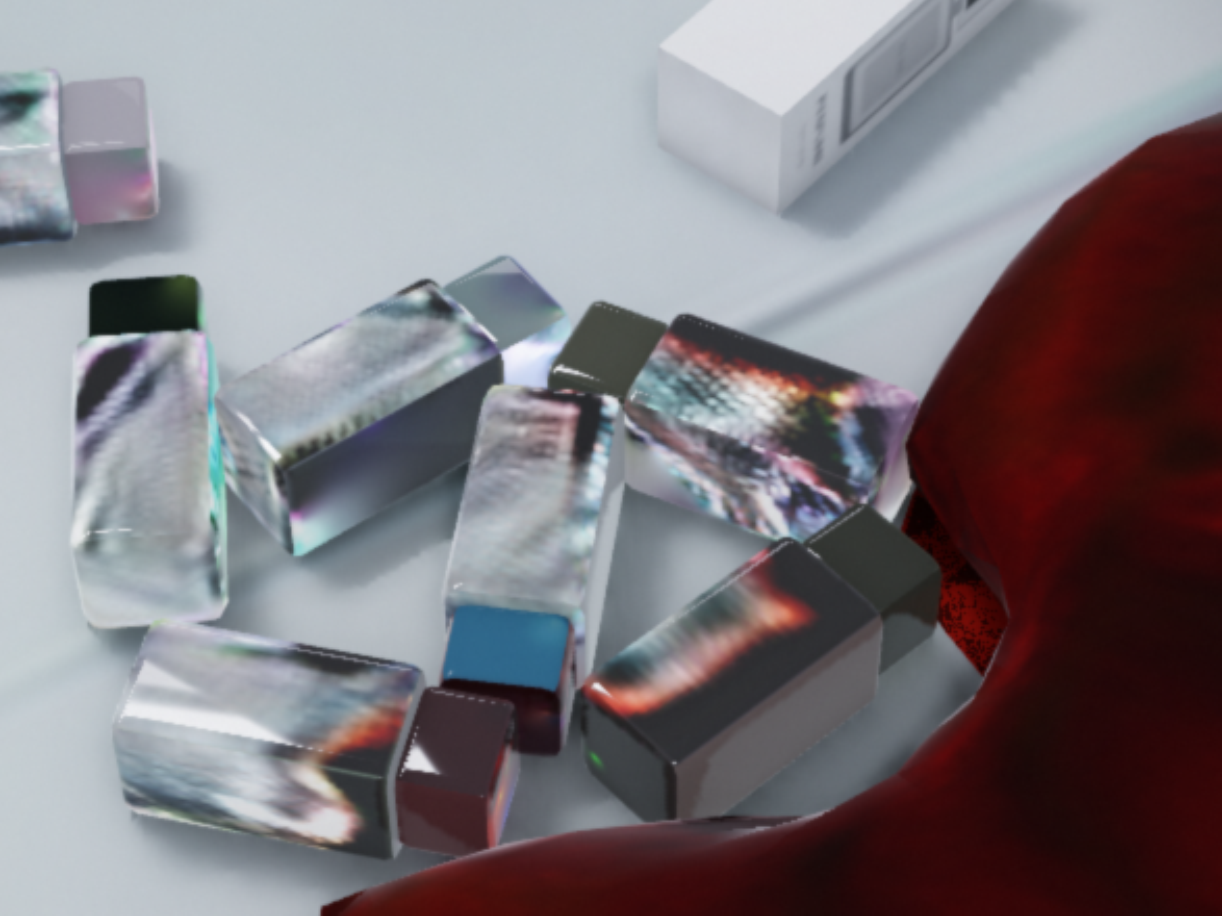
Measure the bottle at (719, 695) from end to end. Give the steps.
Real size ≈ 10.1 cm
Opposite edges: (602, 784), (919, 546)
Apparent size = √((919 - 602)² + (784 - 546)²) = 396 px
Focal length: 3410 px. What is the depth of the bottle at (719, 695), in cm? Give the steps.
Distance = focal length · real size / apparent size = 3410 · 10.1 / 396 = 87.0 cm
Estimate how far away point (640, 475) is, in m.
0.921
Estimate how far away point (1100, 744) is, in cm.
79.2
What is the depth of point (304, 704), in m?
0.838
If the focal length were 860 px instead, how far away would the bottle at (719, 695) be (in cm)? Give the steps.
Distance = focal length · real size / apparent size = 860 · 10.1 / 396 = 21.9 cm
